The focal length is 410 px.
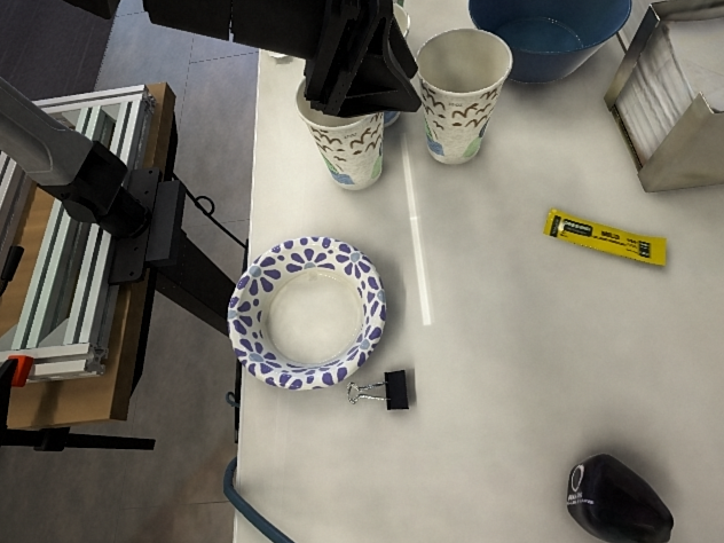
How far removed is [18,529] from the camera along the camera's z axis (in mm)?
1182

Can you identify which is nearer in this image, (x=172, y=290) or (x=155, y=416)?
(x=172, y=290)

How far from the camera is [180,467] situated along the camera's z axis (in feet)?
3.926

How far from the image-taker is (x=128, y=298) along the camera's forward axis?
1.977 ft

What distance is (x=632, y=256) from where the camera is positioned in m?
0.395

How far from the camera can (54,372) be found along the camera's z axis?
0.527m

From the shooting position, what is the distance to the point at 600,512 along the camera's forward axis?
282 millimetres

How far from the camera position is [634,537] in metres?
0.276

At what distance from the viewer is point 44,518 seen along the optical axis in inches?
46.70

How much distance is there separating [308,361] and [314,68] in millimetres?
254

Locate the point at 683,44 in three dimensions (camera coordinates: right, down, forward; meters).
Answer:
(0.304, -0.215, 0.390)

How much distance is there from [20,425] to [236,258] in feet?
3.140

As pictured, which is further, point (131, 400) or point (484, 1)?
point (131, 400)

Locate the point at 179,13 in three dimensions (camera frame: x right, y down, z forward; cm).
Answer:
(-11.0, -15.6, 24.9)

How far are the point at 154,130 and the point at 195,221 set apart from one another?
0.860 m

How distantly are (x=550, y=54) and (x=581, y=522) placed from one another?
43.5 centimetres

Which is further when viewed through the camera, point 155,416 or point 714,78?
point 155,416

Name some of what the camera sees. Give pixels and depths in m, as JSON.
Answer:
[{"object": "yellow packet", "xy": [558, 222], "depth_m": 0.422}, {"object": "napkin holder", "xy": [675, 157], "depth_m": 0.378}, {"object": "purple patterned bowl", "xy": [292, 322], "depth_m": 0.415}, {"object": "black binder clip", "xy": [400, 398], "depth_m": 0.363}, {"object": "coffee cup", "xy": [469, 57], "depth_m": 0.421}]
